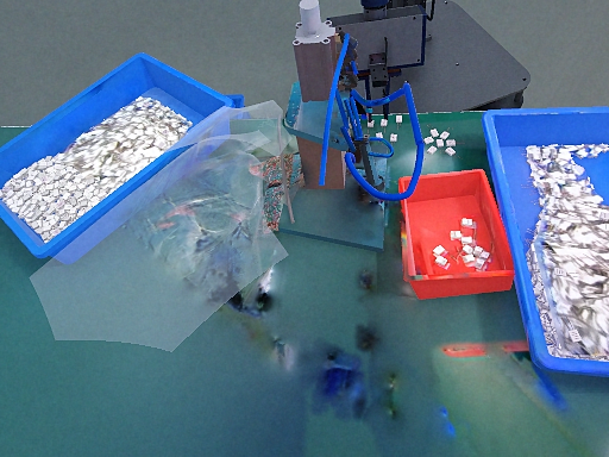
further back: the surface at x=502, y=202 or the blue bin at x=502, y=146: The blue bin at x=502, y=146.
depth to the clear plastic bag at x=212, y=236: 69.7 centimeters.
measured depth of the surface at x=42, y=163: 93.7 centimeters.
